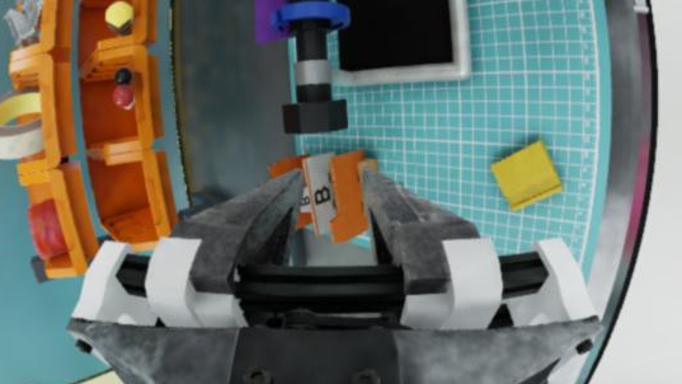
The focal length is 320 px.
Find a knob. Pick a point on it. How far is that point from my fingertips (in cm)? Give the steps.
Where the fingertips would meet: at (332, 172), depth: about 16.0 cm
Knob: at (315, 102), depth: about 17.3 cm
Forward = object depth - fingertip depth = 17.3 - 16.0 = 1.3 cm
Right of the fingertips: about -1.1 cm
Down from the fingertips: about -3.8 cm
Straight-line distance = sqrt(forward^2 + right^2 + down^2) = sqrt(1.3^2 + (-1.1)^2 + (-3.8)^2) = 4.2 cm
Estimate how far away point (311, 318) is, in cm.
6.5
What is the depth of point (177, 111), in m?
0.600
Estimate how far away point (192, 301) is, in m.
0.068
